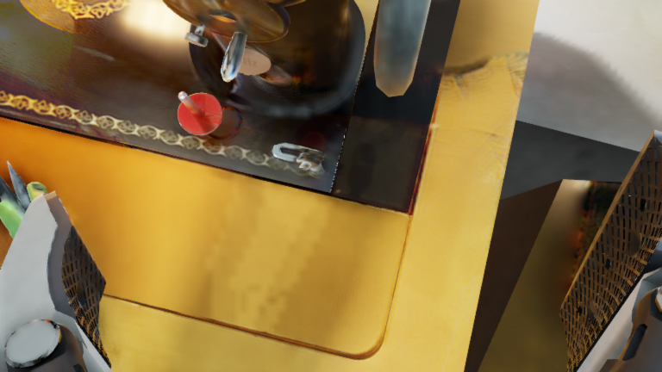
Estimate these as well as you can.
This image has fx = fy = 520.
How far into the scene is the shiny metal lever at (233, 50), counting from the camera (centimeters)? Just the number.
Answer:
23
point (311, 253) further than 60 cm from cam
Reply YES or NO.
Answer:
NO
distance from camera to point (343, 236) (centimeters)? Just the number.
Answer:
32
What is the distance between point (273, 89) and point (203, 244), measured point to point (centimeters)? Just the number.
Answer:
10
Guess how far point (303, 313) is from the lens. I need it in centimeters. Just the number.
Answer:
31
